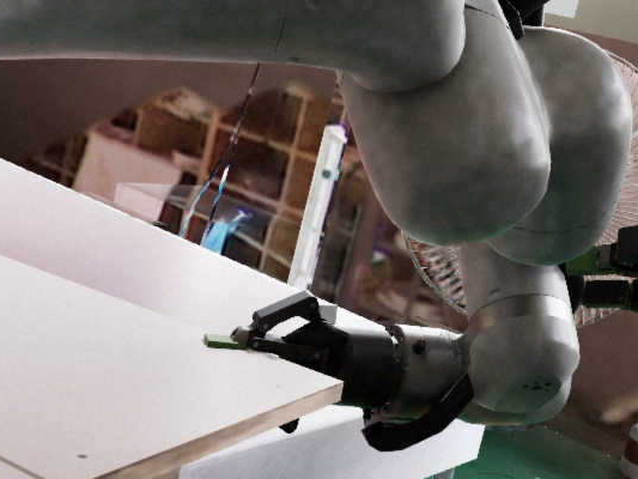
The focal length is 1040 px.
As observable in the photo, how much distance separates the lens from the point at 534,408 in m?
0.961

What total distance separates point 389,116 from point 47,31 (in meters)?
0.197

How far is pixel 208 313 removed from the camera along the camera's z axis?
1.463 metres

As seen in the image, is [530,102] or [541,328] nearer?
[530,102]

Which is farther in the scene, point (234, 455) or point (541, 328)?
point (234, 455)

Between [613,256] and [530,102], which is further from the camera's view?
[613,256]

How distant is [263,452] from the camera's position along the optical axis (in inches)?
45.81

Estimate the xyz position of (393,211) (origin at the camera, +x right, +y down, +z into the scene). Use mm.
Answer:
(41, -16, 582)

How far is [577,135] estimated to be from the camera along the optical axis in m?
0.636

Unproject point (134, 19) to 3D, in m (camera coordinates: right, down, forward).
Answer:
(-0.084, -0.100, 0.476)

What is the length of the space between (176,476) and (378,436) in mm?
217

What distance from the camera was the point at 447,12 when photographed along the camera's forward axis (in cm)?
53.0

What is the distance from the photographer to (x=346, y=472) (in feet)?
4.348

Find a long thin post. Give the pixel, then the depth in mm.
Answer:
(304,243), 2649 mm

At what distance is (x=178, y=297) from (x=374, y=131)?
96.0 centimetres

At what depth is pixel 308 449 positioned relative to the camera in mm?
1236

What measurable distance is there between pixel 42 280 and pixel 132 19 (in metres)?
0.626

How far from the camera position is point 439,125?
55.3 centimetres
